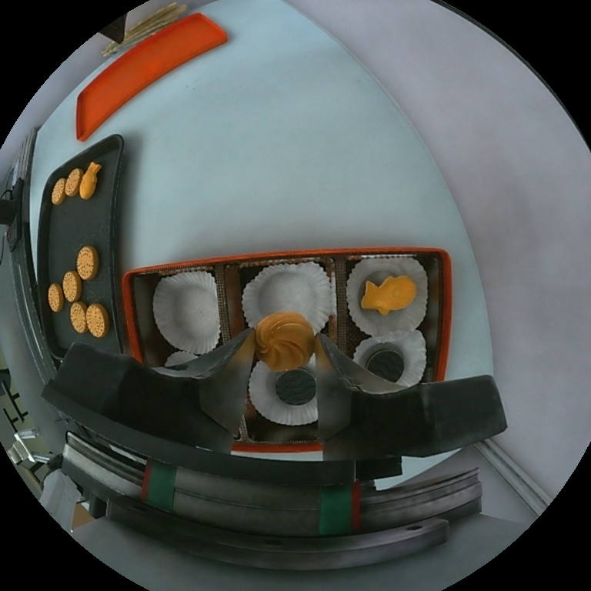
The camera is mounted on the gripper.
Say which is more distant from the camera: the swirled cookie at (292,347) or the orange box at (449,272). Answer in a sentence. Between the swirled cookie at (292,347) and the orange box at (449,272), the one lying at greater depth is the orange box.
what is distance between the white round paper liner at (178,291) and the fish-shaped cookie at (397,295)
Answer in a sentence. The Euclidean distance from the white round paper liner at (178,291) to the fish-shaped cookie at (397,295) measures 23.7 centimetres.
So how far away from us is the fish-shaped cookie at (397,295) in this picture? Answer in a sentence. In camera coordinates, the fish-shaped cookie at (397,295) has a depth of 21.2 centimetres.
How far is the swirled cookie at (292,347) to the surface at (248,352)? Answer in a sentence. distance from the swirled cookie at (292,347) to the surface at (248,352) is roughly 2.6 centimetres
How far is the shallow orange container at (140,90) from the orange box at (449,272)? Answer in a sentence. The shallow orange container at (140,90) and the orange box at (449,272) are 51.6 centimetres apart.
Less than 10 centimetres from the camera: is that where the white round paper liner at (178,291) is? No.
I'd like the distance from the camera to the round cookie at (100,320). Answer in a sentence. From where the picture was taken, the round cookie at (100,320) is about 23.2 centimetres away.
